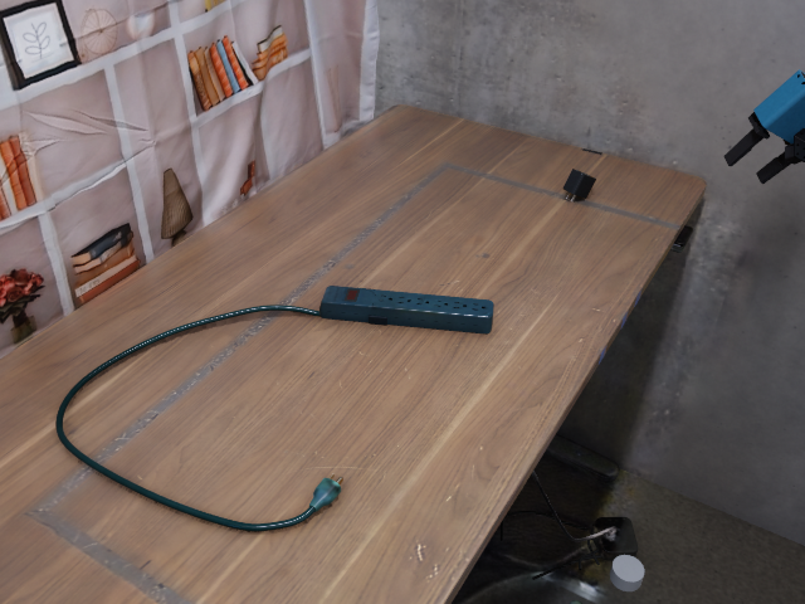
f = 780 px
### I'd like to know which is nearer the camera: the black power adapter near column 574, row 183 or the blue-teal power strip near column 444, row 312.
the blue-teal power strip

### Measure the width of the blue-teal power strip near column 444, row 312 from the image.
0.06 metres

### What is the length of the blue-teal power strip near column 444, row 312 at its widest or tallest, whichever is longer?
0.26 metres

